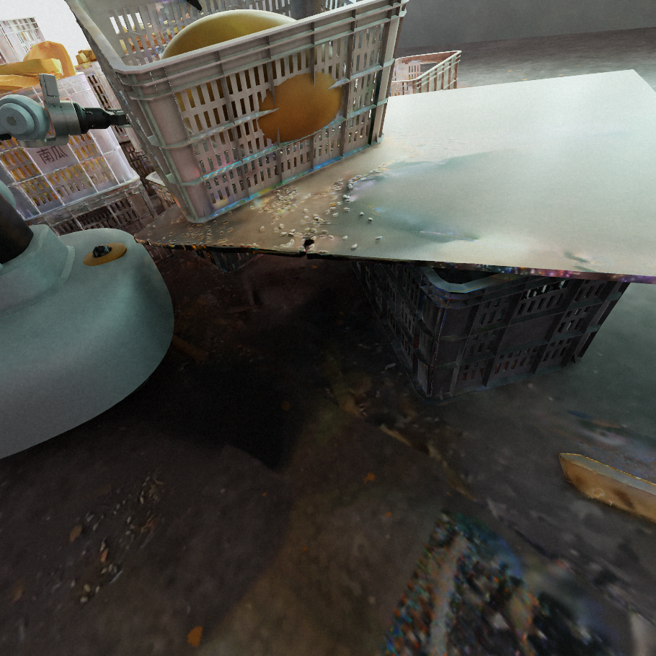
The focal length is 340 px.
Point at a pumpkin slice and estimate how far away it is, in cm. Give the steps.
Position in the image: (575, 471)
Opposite edges: (628, 511), (641, 478)
Apparent size = √((641 - 628)² + (511 - 478)²) = 35 px
Real size ≈ 4.9 cm
Distance = focal length × real size / apparent size = 340 × 4.9 / 35 = 47.6 cm
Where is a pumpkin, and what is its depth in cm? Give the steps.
Position in the image: (294, 107)
Opposite edges: (293, 76), (309, 134)
Apparent size = √((309 - 293)² + (134 - 76)²) = 60 px
Real size ≈ 11.2 cm
Distance = focal length × real size / apparent size = 340 × 11.2 / 60 = 63.5 cm
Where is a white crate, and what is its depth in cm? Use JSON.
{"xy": [44, 164], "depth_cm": 95.3}
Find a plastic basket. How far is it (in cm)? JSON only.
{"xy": [168, 138], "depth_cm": 55.6}
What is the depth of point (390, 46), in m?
0.662
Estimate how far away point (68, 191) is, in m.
1.012
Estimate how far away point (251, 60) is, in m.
0.536
